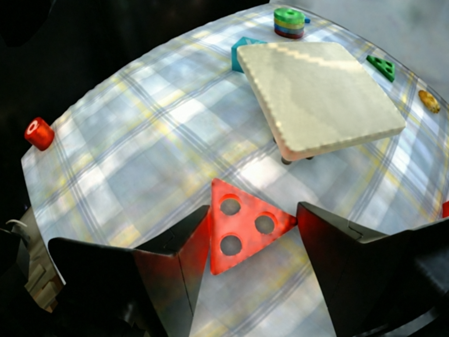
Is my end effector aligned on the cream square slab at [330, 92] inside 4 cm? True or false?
False.
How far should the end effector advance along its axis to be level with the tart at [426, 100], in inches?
4.4 in.
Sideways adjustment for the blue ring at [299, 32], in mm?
Right: 85 mm.
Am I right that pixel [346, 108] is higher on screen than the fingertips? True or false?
True.
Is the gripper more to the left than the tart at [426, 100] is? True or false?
True.
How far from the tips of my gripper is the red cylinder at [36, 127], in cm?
23.6 cm.
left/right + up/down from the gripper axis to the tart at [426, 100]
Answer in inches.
Right: 10.4 in / up: 3.6 in.
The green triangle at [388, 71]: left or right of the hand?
Right.
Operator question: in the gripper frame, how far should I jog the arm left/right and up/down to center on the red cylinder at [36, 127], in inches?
Left: 8.8 in / up: 2.0 in.
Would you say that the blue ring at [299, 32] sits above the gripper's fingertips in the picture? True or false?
True.
